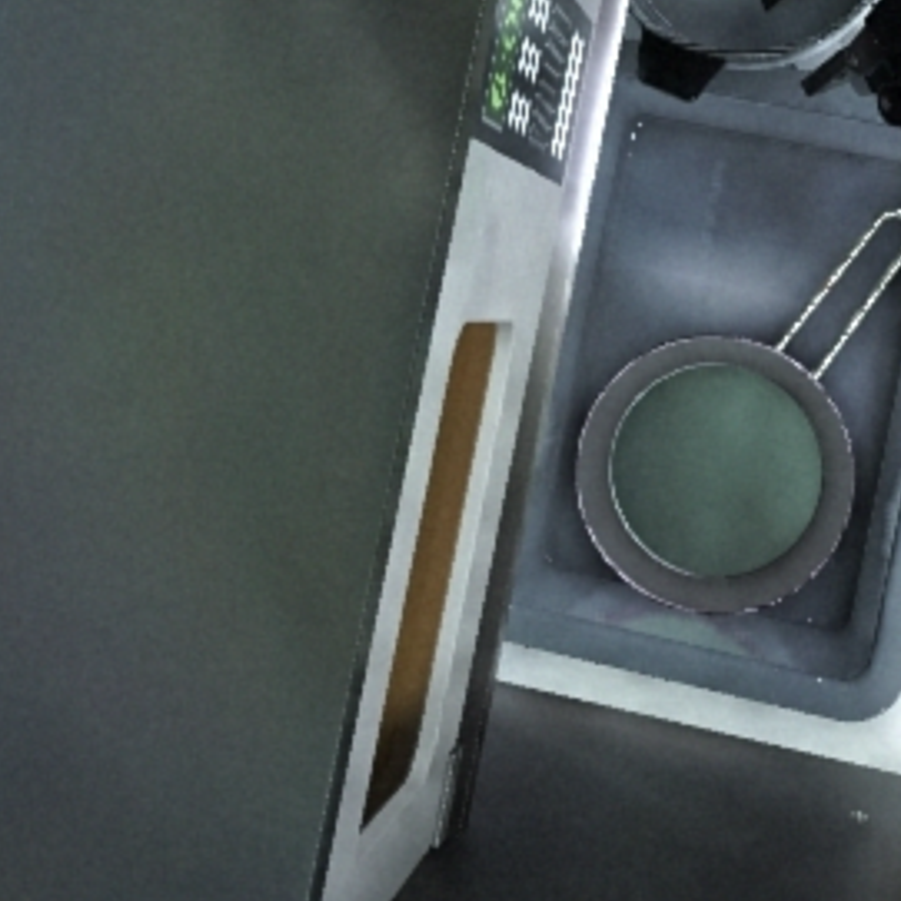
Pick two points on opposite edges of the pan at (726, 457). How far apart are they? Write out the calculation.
Physical size ≈ 10.1 cm
Edge pixels: (622, 367), (844, 423)
Apparent size = sqrt((844 - 622)^2 + (423 - 367)^2) = 229 px
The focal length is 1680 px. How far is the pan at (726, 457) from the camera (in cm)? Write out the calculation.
Depth = focal length * physical size / apparent size = 1680 * 10.1 / 229 = 74.1 cm
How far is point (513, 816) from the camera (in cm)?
53.4
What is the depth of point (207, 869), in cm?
33.8
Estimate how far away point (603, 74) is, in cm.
50.5
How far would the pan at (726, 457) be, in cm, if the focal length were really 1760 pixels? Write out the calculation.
Depth = focal length * physical size / apparent size = 1760 * 10.1 / 229 = 77.6 cm
